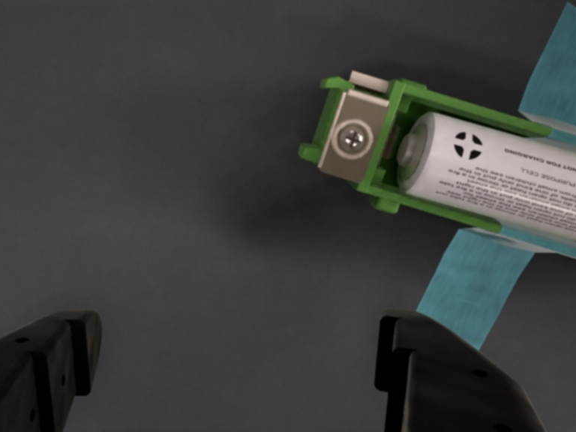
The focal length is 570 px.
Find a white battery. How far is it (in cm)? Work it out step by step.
Position in the image: (483, 183)
Edge pixels: (498, 218), (521, 137)
Size in pixels = √((521 - 498)² + (218 - 137)²) = 84 px
Physical size ≈ 1.4 cm
Distance = focal length · physical size / size in pixels = 570 · 1.4 / 84 = 9.5 cm
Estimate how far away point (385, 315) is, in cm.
7.7
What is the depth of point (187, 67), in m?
0.11
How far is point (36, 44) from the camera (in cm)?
11.0
